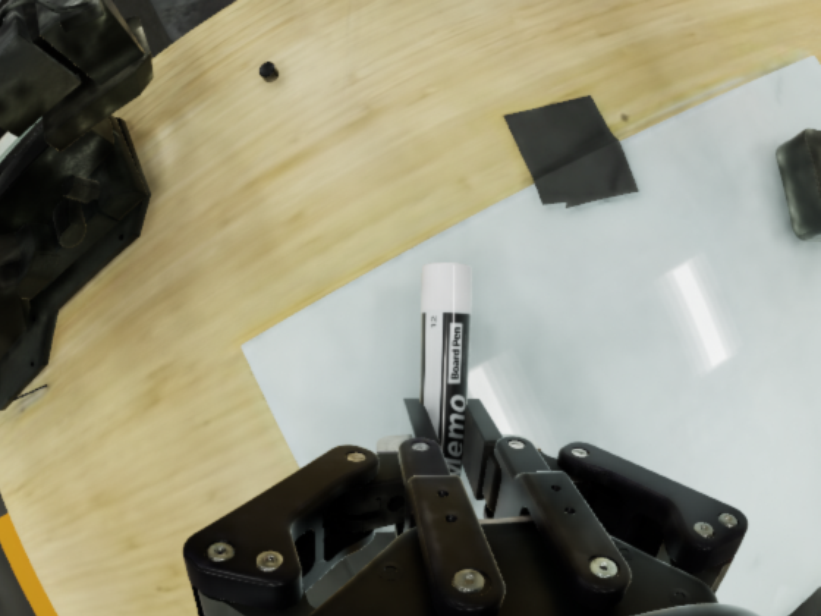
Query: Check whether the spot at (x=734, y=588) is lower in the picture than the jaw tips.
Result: yes
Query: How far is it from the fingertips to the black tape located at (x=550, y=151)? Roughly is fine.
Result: about 5 in
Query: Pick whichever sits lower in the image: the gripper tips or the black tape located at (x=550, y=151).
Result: the gripper tips
